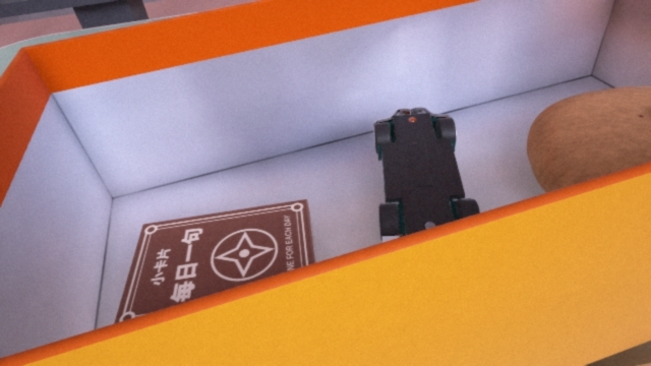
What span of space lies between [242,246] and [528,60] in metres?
0.16

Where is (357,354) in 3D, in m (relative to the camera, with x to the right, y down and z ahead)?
(0.006, 0.030, 0.075)

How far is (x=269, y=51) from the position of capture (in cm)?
16.6

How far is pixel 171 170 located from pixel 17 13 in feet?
1.20

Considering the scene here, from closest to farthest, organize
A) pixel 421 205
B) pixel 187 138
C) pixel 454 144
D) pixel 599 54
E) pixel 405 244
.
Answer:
pixel 405 244 < pixel 421 205 < pixel 454 144 < pixel 187 138 < pixel 599 54

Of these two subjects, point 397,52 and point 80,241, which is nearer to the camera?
point 80,241

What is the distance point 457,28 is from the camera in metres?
0.18

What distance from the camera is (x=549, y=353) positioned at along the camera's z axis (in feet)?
0.33

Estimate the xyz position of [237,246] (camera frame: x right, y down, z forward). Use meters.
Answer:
(-0.026, 0.019, 0.129)

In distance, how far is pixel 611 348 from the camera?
0.364 feet

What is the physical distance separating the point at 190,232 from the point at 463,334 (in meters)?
0.09

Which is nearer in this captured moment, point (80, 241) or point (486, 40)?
point (80, 241)

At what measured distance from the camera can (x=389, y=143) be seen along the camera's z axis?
0.15 metres

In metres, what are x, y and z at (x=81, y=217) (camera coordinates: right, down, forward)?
(-0.085, 0.012, 0.149)

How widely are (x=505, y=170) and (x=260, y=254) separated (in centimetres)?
10.7

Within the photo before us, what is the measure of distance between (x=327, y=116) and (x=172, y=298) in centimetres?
10.6

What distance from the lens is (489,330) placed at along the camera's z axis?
3.31 inches

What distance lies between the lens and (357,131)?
20.1cm

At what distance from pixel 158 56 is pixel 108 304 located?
0.09 m

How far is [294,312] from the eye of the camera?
2.44 inches

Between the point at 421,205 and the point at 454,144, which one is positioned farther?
the point at 454,144

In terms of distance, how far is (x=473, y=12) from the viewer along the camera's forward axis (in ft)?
0.59

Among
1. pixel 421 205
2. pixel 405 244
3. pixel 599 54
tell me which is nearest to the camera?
pixel 405 244
